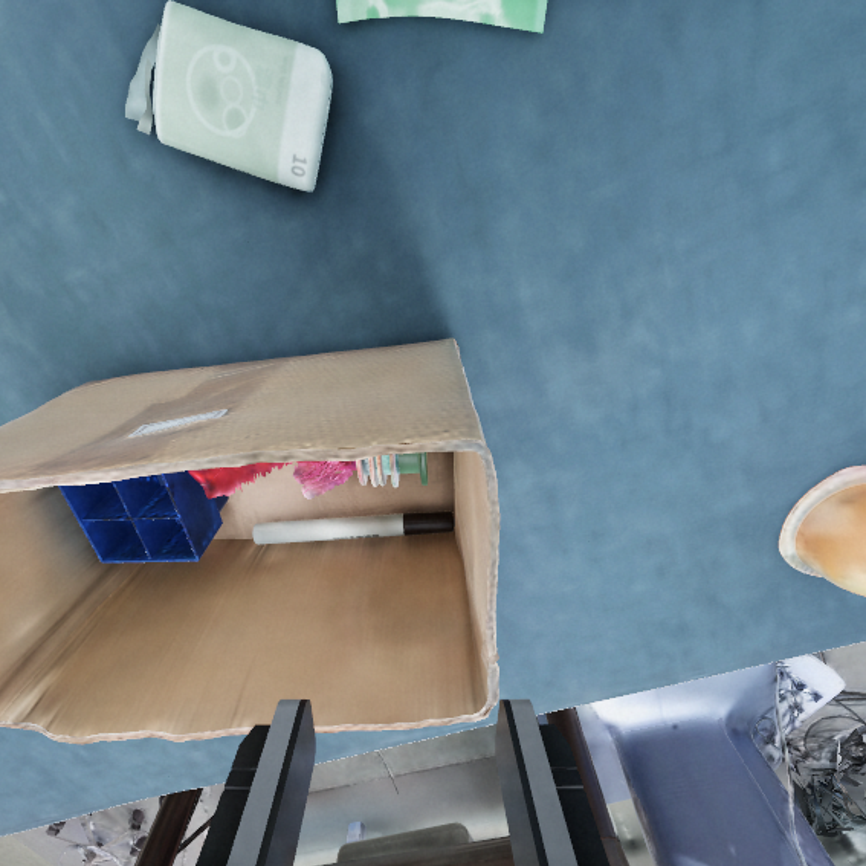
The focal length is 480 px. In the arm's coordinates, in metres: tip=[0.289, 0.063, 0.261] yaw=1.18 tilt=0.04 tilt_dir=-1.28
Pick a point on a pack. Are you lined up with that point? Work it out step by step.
Pack: pixel (223, 64)
Spot straight below the gripper: (419, 442)
Gap right in the picture: about -0.090 m
Gap up in the picture: about 0.174 m
Picture right, in the arm's axes = (cos(yaw), sin(yaw)) = (cos(1.18), sin(1.18)) = (0.381, 0.925)
Picture up, in the arm's axes = (-sin(yaw), cos(yaw)) = (-0.925, 0.381)
Move = gap right * picture right + gap up * picture up = -0.090 * (0.381, 0.925) + 0.174 * (-0.925, 0.381) = (-0.195, -0.017) m
New position = tip + move = (0.289, 0.063) + (-0.195, -0.017) = (0.094, 0.046) m
Length of the move = sqrt((-0.195)^2 + (-0.017)^2) = 0.196 m
Lined up (within 0.02 m)? 0.196 >= 0.02, so no
